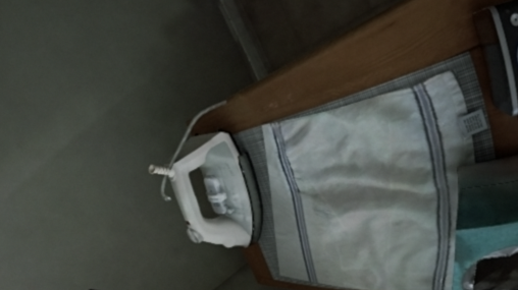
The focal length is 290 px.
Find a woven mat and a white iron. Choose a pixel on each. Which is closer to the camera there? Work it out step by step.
Woven mat: at (469, 82), depth ≈ 23.3 cm
White iron: at (222, 171), depth ≈ 48.9 cm
Depths: 23.3 < 48.9
Closer: woven mat
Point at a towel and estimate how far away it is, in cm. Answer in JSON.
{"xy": [363, 208], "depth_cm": 36.1}
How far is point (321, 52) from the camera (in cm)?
36.3
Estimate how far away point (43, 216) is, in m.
0.54
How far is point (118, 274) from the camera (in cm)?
59.9
